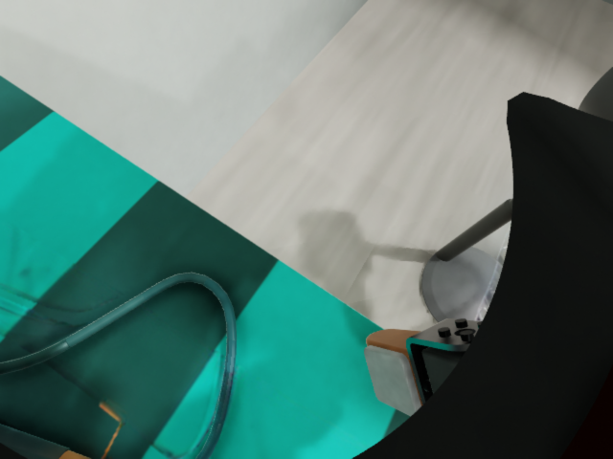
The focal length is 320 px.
Relative to the camera, the soldering iron cord at pixel 46,355 sits at a depth of 14.2cm.
The distance between the camera and pixel 464,254 comes out to 97.7cm.
The camera depth at pixel 514,277 is 1.6cm.
